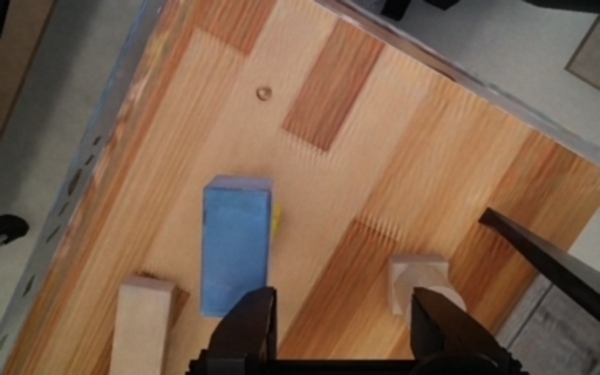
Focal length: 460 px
Query: What would it take, sideways and vertically, for the arm to point at the blue block at (226, 264), in centimeters? Number only. Use signs: + is right and down.
Result: [-4.9, -0.8]
Query: is the gripper right of the wooden block at (435, 261)
Yes or no?
Result: No.
Query: Going 9cm along the direction the fingers point: short of the wooden block at (435, 261) still? Yes or no?
Result: No.
Query: Which direction along each gripper axis, and how far, to get the fingertips on the spot at (478, 131), in centimeters? Number only. Count right and down and forward as positive.
Result: [8.0, -6.1, 8.7]
Query: Report fingertip-to-plain wooden block at (150, 304) range. I need it in centimeters. Number only.
Result: 12.5
Query: Is the spot at (182, 143) less than 20cm away from the gripper tips or not? Yes or no?
Result: Yes.
Query: Where does the spot at (574, 210) sit relative to the end effector, in its frame, along all three axes, in centimeters? Number only. Positive means right and down and forward.
Result: [13.8, -1.7, 8.7]
